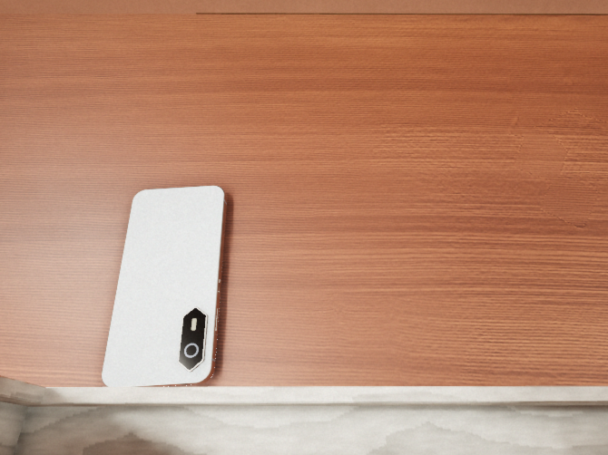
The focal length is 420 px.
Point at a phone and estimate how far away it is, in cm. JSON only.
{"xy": [188, 229], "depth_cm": 30.5}
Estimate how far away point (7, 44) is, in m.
0.401
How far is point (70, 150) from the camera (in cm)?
34.8
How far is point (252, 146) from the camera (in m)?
0.345
